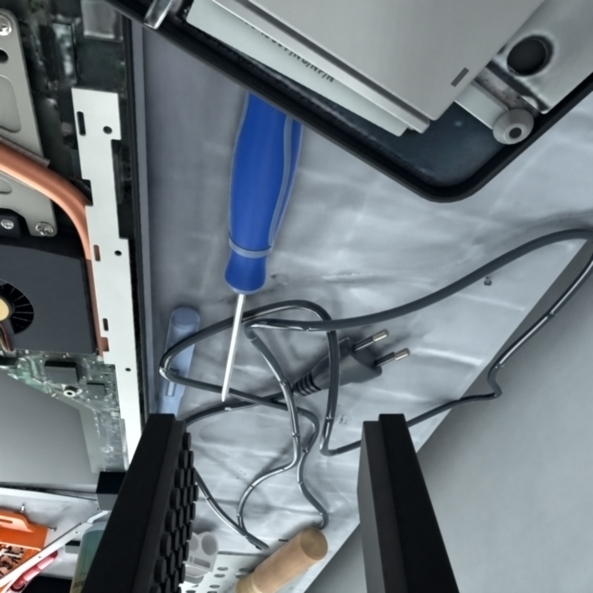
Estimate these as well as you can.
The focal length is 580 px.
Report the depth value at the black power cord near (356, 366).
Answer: Around 277 mm.
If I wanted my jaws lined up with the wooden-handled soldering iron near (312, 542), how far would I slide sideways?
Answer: 15 mm right.
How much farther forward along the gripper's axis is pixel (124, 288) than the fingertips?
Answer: 110 mm in the pointing direction.
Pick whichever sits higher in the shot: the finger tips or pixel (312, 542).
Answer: In the shot, the finger tips appear higher than pixel (312, 542).
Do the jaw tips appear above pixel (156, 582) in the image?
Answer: Yes.
